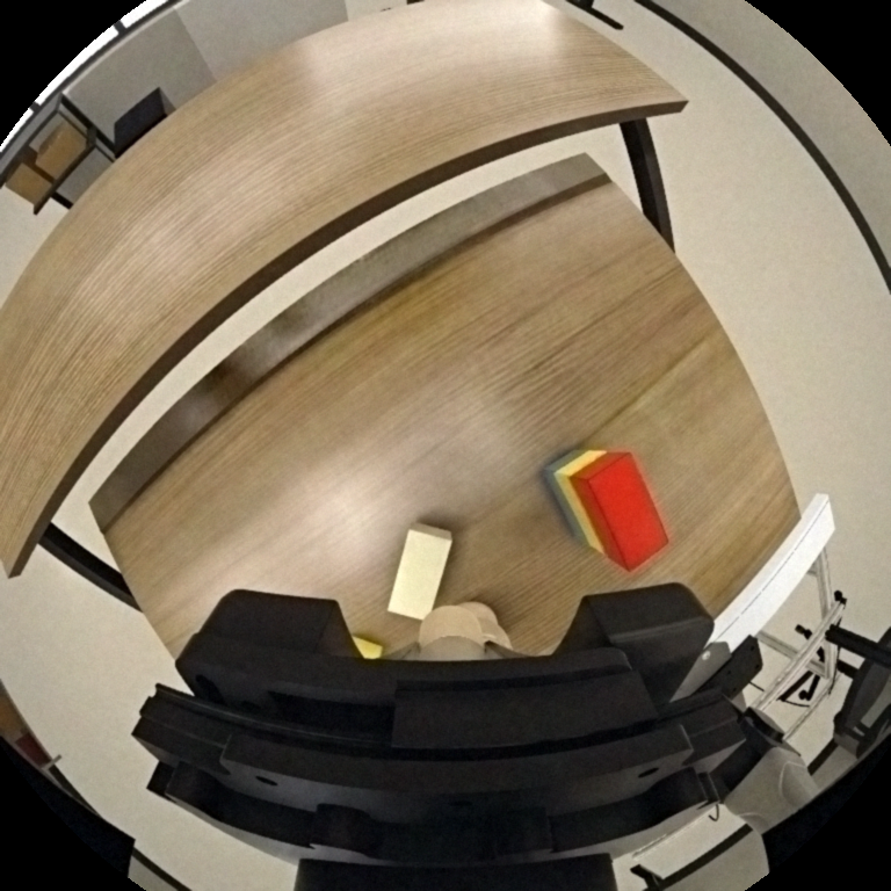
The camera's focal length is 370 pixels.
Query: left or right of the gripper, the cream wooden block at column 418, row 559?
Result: left
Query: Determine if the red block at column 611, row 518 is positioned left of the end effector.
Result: no
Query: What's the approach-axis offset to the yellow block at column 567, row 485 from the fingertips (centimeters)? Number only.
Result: 8.9
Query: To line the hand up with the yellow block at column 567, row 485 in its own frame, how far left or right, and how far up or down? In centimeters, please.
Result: 7.3 right / 3.7 up
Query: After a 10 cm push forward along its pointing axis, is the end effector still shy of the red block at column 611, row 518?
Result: no
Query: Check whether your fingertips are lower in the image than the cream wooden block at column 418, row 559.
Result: yes
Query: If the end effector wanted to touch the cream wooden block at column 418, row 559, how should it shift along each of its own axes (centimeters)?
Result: 2.0 left / 1.8 down / 9.1 forward
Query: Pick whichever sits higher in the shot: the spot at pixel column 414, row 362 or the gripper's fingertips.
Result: the spot at pixel column 414, row 362
